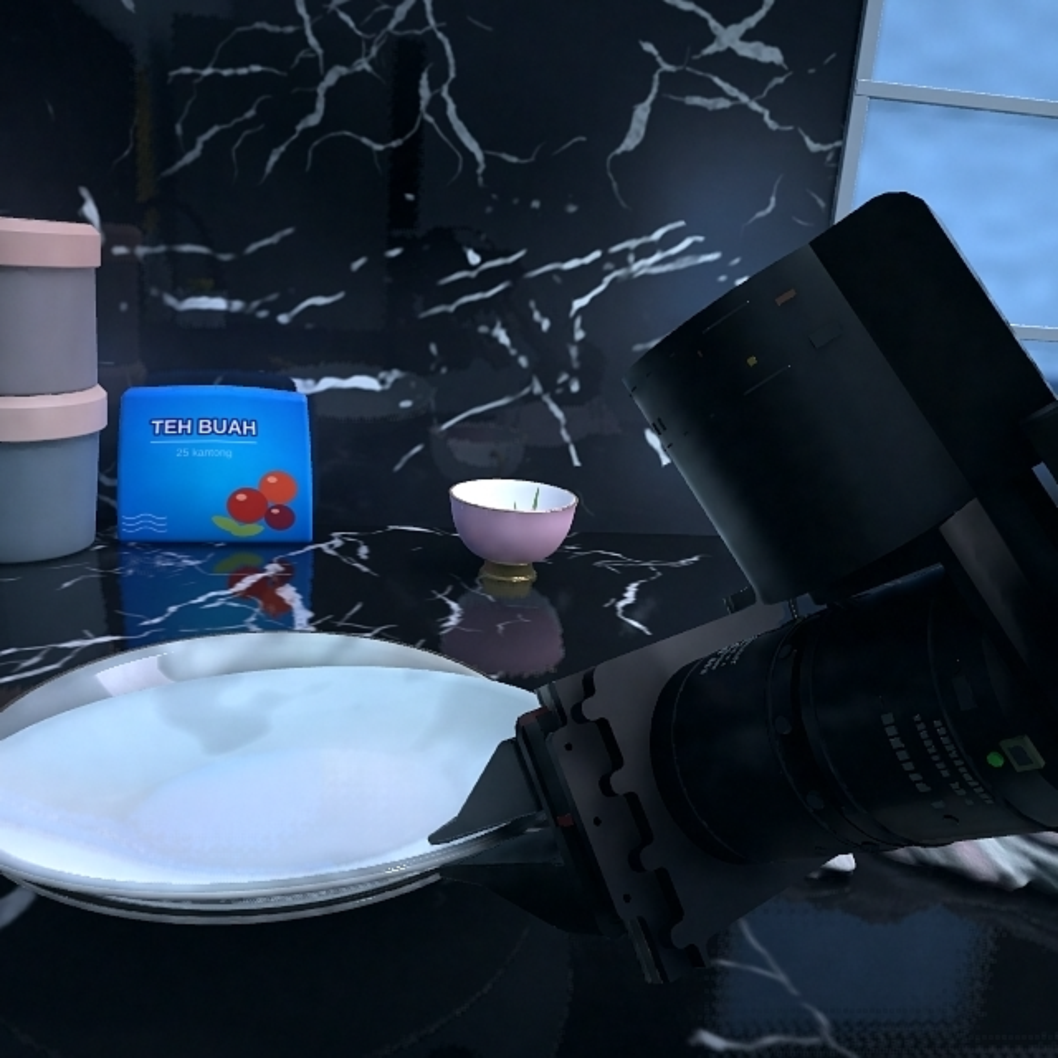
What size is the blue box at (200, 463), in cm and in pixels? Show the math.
Real size ≈ 13.8 cm
Endpoints: (117, 463), (310, 463)
Size in the image = 310 - 117 = 193 px
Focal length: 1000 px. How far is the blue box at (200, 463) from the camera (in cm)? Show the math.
Distance from the camera = focal length × real size / size in the image = 1000 × 13.8 / 193 = 71.5 cm
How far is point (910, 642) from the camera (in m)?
0.20
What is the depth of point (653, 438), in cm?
86.2
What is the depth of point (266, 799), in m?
0.39
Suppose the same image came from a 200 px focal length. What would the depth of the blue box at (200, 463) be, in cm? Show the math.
Distance from the camera = focal length × real size / size in the image = 200 × 13.8 / 193 = 14.3 cm
